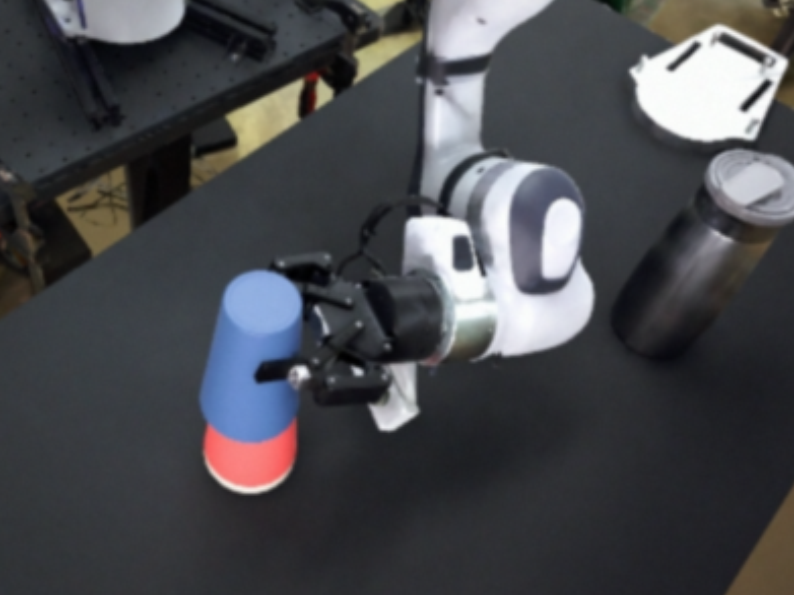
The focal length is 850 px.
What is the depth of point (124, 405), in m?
0.845
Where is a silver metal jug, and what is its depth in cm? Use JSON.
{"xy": [699, 234], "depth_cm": 79.4}
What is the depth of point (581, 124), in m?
1.146
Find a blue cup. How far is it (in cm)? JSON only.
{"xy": [256, 409], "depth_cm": 69.1}
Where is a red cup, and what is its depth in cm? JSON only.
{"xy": [242, 470], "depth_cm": 76.7}
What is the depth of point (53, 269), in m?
1.415
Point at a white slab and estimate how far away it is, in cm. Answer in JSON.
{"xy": [703, 122], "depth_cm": 113.4}
